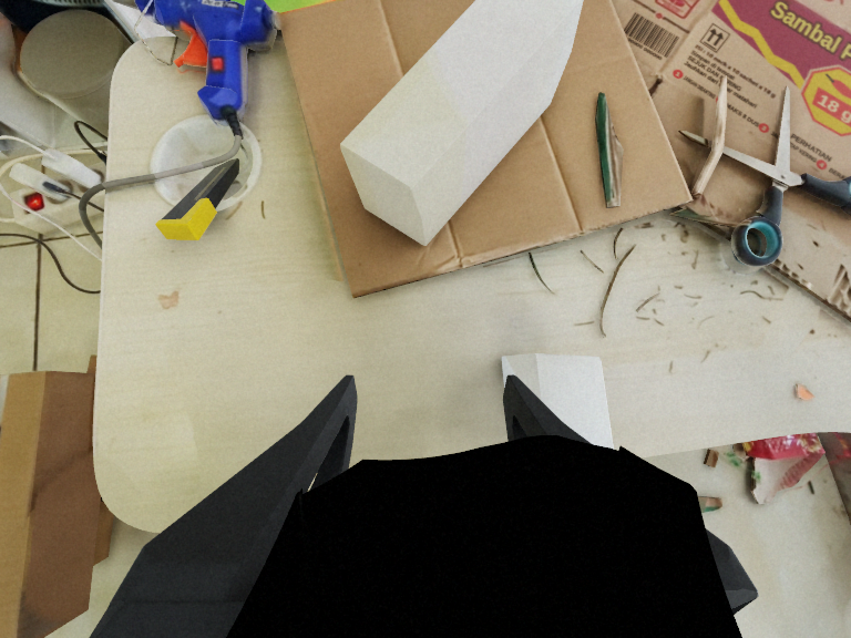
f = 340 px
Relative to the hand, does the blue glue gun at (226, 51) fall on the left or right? Left, I think.
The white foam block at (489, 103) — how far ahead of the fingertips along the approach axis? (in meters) The white foam block at (489, 103) is 0.124 m ahead.
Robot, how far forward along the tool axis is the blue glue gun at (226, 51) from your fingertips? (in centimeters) 22.8 cm forward.
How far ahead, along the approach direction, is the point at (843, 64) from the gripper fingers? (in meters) 0.254 m from the fingertips.
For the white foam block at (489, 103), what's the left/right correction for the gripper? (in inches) 1.3 in to the right, approximately.
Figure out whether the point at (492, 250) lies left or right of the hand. Easy: right.
